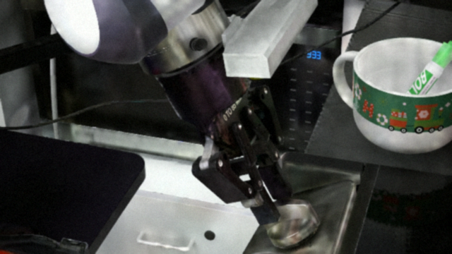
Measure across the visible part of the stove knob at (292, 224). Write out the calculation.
Actual span ≈ 4.4 cm
Opposite edges: (280, 200), (300, 241)
Span in pixels = sqrt((300 - 280)^2 + (241 - 200)^2) = 46 px
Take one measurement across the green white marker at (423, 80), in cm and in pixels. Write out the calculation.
Actual span ≈ 1.8 cm
Opposite edges: (418, 76), (432, 86)
Span in pixels = sqrt((432 - 418)^2 + (86 - 76)^2) = 17 px
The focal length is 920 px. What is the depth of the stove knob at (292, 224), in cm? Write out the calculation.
Distance = focal length * actual span / span in pixels = 920 * 4.4 / 46 = 88.0 cm
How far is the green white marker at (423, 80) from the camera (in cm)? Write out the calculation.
Distance = focal length * actual span / span in pixels = 920 * 1.8 / 17 = 97.4 cm
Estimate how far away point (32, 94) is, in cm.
184.2
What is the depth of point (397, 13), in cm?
124.7
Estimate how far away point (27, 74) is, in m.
1.807
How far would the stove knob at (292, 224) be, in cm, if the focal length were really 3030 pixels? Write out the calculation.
Distance = focal length * actual span / span in pixels = 3030 * 4.4 / 46 = 289.8 cm
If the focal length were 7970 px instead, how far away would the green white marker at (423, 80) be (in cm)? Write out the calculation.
Distance = focal length * actual span / span in pixels = 7970 * 1.8 / 17 = 843.9 cm
